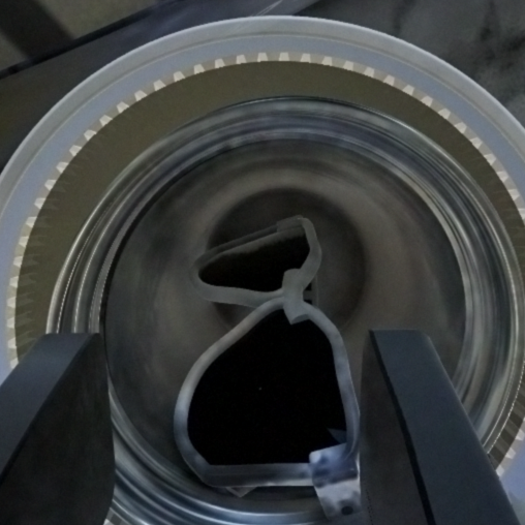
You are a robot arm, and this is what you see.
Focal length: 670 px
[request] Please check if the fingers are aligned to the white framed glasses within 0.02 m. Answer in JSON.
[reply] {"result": false}
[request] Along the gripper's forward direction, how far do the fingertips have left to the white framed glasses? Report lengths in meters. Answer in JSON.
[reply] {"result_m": 0.089}
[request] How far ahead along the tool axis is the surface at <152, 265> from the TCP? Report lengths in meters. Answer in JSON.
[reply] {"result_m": 0.108}
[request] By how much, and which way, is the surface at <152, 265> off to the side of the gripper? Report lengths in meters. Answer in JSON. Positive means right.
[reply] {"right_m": -0.030}
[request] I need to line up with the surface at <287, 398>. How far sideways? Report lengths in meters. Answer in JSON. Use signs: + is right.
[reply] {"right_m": 0.007}
